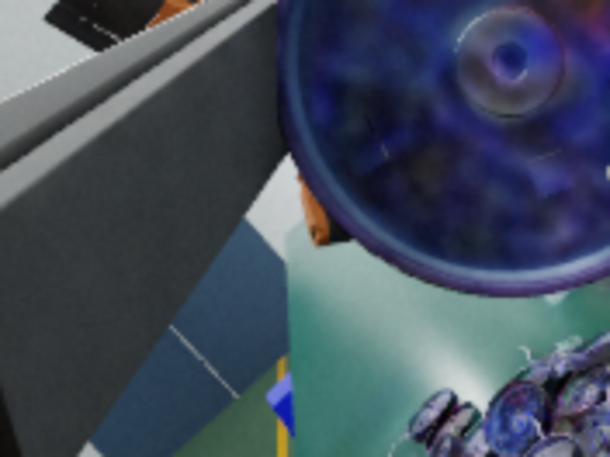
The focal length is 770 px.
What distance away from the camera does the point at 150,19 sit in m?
0.456

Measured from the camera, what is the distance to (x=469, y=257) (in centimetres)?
10.4

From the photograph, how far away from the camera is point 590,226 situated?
99 millimetres

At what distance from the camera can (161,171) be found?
0.072 metres

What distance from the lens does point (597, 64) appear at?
3.75 inches

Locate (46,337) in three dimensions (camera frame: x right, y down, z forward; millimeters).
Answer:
(-16, 7, 58)

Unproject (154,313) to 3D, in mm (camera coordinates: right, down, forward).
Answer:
(-11, 7, 72)

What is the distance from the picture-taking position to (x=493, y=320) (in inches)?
36.47

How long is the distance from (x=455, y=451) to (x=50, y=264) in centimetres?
65.3

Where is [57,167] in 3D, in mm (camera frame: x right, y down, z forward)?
(-15, -4, 58)

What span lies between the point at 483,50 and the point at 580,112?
1.6 centimetres

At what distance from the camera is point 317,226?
0.257 metres

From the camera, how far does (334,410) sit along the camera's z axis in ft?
3.709

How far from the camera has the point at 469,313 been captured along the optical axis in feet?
3.337
